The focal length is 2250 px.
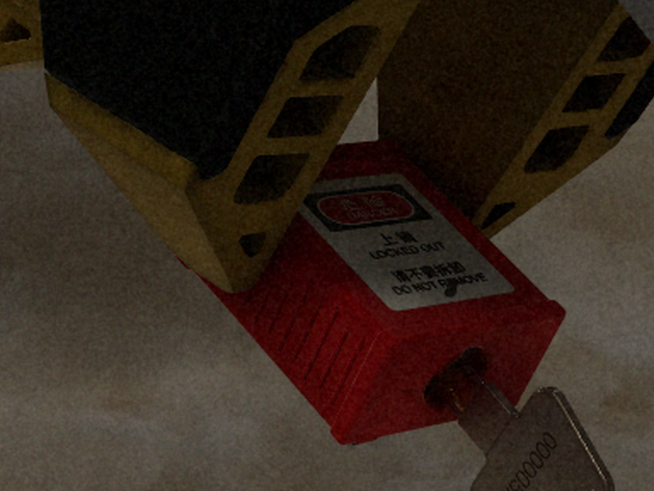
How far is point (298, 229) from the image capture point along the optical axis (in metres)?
0.334

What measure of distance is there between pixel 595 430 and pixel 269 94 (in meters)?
0.203

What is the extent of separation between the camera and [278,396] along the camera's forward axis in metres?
0.484

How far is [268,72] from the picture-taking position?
29.6 cm

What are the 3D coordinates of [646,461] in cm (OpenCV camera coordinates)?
(6.8, 4.6, 47.9)

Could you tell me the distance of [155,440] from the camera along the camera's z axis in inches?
18.66

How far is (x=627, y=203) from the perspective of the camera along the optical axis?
0.528m

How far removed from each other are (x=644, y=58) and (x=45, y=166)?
20.6 centimetres

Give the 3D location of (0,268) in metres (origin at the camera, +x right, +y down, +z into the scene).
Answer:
(-0.073, 0.005, 0.502)

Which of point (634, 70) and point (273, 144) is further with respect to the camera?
point (634, 70)

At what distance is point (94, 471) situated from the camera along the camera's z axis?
1.534 ft

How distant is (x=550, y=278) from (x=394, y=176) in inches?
6.29

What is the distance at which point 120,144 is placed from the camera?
1.034 ft

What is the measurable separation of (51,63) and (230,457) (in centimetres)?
16.5

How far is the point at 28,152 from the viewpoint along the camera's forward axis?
526 millimetres

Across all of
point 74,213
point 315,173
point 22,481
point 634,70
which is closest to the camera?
point 315,173

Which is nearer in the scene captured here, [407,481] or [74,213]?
[407,481]
